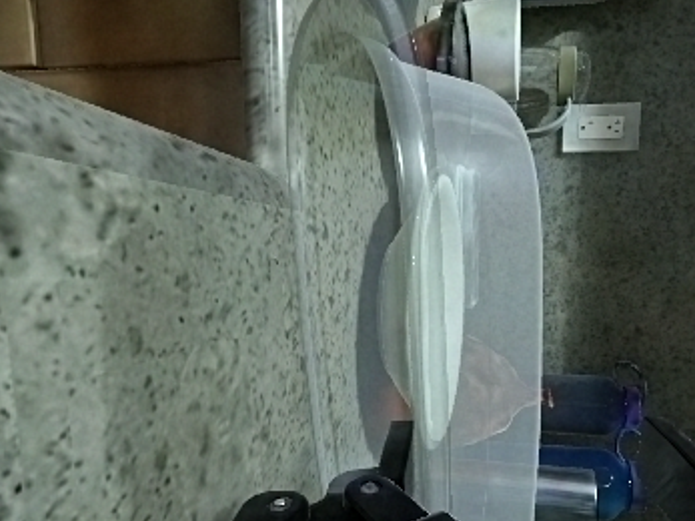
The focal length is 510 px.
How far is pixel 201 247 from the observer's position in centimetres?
18.7

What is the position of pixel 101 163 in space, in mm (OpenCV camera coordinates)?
(-60, -23, 151)

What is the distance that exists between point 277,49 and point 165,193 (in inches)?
4.38

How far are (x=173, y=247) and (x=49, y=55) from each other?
8.43 inches

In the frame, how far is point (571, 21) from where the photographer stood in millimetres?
777

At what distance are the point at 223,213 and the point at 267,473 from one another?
0.110m

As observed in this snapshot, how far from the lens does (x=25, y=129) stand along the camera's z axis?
0.133m

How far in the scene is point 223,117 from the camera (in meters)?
0.296

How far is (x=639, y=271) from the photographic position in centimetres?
73.3

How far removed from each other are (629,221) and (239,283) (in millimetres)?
721

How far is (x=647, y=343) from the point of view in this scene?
72.6 cm

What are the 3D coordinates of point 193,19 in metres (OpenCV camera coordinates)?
(-0.073, -0.118, 0.302)

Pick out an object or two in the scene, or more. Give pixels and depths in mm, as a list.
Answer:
- dark blue water bottle (585, 395): 667 mm
- glass container (553, 75): 696 mm

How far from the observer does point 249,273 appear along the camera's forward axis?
0.214 metres

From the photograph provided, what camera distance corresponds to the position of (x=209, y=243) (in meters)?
0.191
